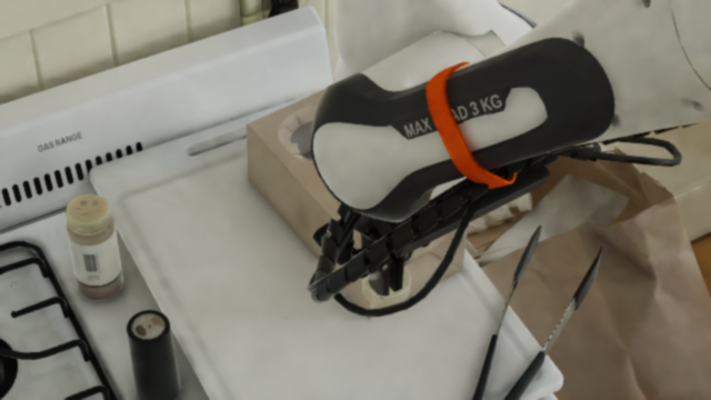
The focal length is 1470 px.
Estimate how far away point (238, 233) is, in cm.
141.4
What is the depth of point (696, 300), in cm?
158.6
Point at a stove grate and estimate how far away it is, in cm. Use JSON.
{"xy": [67, 346], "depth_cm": 133.4}
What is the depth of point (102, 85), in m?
1.470
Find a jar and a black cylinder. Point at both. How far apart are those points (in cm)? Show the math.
Jar: pixel (92, 256), depth ~ 136.0 cm
Black cylinder: pixel (158, 373), depth ~ 128.8 cm
Offset across the image ~ 12.3 cm
Depth offset = 136.0 - 128.8 = 7.2 cm
Total distance = sqrt(offset across the image**2 + depth offset**2) = sqrt(12.3**2 + 7.2**2) = 14.3 cm
